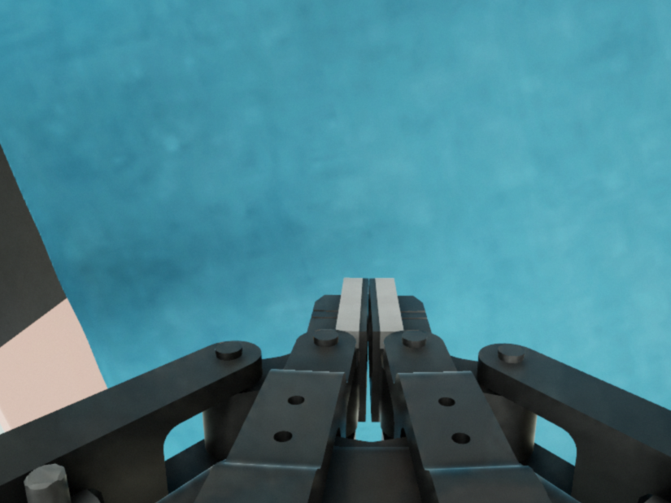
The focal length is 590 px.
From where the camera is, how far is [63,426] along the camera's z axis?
9.0 cm

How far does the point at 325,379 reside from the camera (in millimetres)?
92

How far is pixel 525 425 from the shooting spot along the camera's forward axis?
0.350ft

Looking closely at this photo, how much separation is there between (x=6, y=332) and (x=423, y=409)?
1.398 feet

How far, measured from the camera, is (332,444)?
8.2cm

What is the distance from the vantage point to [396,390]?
0.316 ft

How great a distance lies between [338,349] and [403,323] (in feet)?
0.091

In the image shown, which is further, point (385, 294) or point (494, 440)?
point (385, 294)

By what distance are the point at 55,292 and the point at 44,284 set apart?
15 millimetres

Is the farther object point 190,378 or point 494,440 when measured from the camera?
point 190,378

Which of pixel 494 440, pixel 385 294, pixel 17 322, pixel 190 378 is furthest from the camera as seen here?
pixel 17 322

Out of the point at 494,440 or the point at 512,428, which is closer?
the point at 494,440

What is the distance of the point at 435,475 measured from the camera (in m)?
0.066

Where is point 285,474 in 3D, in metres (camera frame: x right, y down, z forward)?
(-0.006, 0.025, 0.067)

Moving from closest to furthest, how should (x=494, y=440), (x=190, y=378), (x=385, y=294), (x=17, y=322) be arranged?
(x=494, y=440) → (x=190, y=378) → (x=385, y=294) → (x=17, y=322)

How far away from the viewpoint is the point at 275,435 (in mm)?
78

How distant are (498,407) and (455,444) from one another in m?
0.034

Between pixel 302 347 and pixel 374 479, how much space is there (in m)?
0.040

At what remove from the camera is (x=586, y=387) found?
0.098m

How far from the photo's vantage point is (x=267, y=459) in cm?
7.3

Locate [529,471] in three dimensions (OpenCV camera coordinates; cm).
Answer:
(2.2, 2.5, 6.6)

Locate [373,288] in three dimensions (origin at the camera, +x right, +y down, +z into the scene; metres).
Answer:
(0.010, 0.009, 0.147)
